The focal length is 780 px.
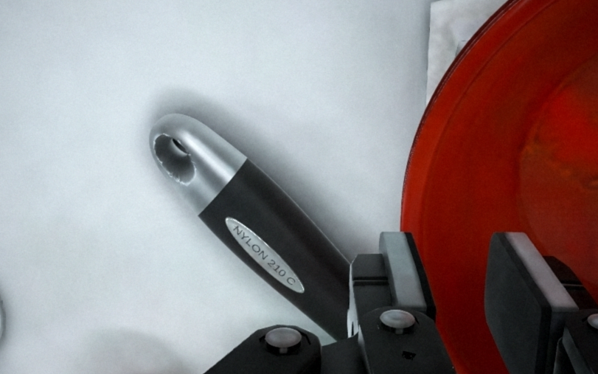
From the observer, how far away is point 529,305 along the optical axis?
138 millimetres

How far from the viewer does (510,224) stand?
0.852 feet

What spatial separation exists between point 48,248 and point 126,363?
0.058 metres

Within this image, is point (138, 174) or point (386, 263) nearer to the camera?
point (386, 263)

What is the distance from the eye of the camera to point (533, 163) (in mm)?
255

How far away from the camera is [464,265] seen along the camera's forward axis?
0.802 ft

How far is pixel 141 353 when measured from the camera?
322mm

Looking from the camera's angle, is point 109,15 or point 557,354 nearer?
point 557,354

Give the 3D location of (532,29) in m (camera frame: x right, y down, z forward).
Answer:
(0.061, -0.041, 0.204)

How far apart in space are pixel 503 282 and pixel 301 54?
0.138 m

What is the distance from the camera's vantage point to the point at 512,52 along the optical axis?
211 mm

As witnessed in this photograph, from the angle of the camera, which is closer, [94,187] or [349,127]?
[349,127]

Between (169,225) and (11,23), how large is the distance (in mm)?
93

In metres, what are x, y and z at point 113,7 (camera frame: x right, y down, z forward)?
(-0.065, -0.063, 0.273)

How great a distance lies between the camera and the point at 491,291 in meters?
0.165

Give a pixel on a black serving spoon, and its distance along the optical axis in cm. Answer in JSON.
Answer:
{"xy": [301, 246], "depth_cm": 26.7}

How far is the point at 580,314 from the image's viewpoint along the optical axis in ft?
0.417
